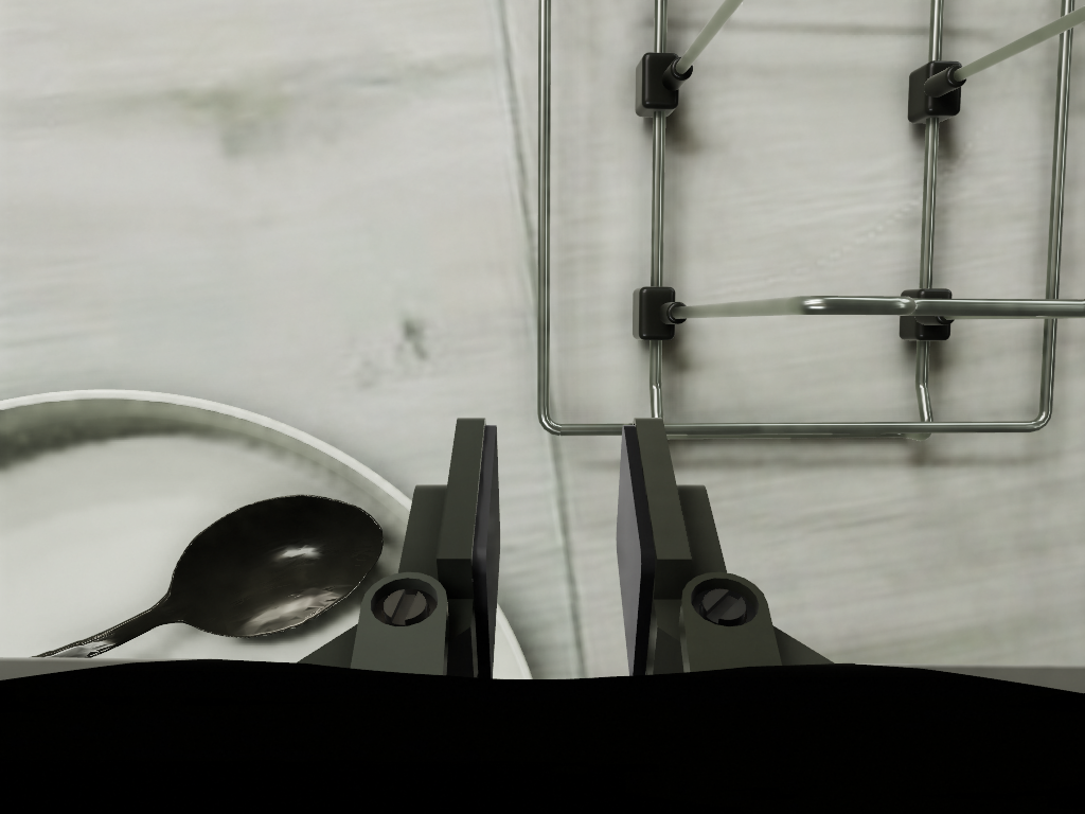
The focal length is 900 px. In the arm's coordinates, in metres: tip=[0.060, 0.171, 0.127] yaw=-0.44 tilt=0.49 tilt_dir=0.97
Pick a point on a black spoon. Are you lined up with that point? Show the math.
Black spoon: pixel (299, 571)
Where the gripper would land: (522, 418)
Offset right in the picture ≈ -0.069 m
Offset up in the picture ≈ -0.046 m
Picture right, in the arm's axes = (cos(yaw), sin(yaw)) = (cos(-0.44), sin(-0.44)) = (0.905, -0.426)
Picture up, in the arm's axes = (-sin(yaw), cos(yaw)) = (0.426, 0.905)
Move = offset right × picture right + offset up × picture up = -0.069 × (0.905, -0.426) + (-0.046) × (0.426, 0.905) = (-0.082, -0.012) m
Target = tip + move = (0.060, 0.171) + (-0.082, -0.012) = (-0.022, 0.159) m
Length of the move = √((-0.082)² + (-0.012)²) = 0.083 m
Lined up (within 0.02 m)? 0.083 ≥ 0.02, so no
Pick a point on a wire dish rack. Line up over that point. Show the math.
Wire dish rack: pixel (940, 94)
Where the gripper would land: (522, 418)
Offset right in the picture ≈ 0.123 m
Offset up in the picture ≈ 0.096 m
Picture right, in the arm's axes = (cos(yaw), sin(yaw)) = (cos(-0.44), sin(-0.44)) = (0.905, -0.426)
Picture up, in the arm's axes = (-sin(yaw), cos(yaw)) = (0.426, 0.905)
Move = offset right × picture right + offset up × picture up = 0.123 × (0.905, -0.426) + 0.096 × (0.426, 0.905) = (0.152, 0.034) m
Target = tip + move = (0.060, 0.171) + (0.152, 0.034) = (0.212, 0.205) m
Length of the move = √(0.152² + 0.034²) = 0.156 m
Lined up to begin with (within 0.02 m)? 0.156 ≥ 0.02, so no
